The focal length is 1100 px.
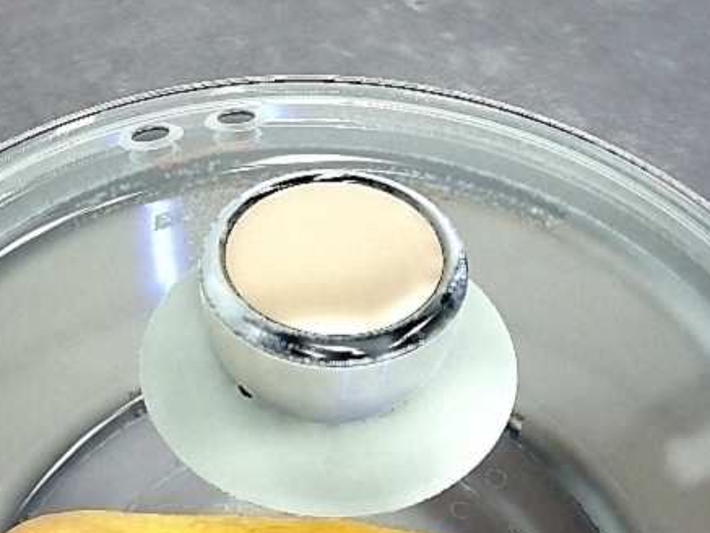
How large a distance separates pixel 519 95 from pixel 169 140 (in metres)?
0.309

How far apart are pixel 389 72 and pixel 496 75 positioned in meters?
0.053

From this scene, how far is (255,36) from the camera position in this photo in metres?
0.566

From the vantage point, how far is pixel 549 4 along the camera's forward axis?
1.967 feet

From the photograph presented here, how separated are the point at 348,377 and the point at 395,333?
0.033 ft

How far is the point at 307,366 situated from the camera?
17.1cm

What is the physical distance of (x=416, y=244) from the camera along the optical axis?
0.185 m

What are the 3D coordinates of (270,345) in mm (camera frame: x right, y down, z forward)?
(-13, 12, 171)

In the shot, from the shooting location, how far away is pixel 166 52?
1.814 ft

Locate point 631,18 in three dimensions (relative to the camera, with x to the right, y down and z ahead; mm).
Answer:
(145, -130, 593)

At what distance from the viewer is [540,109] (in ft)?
1.750

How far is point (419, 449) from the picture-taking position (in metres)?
0.188

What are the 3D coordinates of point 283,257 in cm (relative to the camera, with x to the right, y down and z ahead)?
(-1.2, -0.1, 18.0)

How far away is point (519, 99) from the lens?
21.19 inches

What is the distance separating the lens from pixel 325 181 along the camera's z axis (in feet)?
0.651
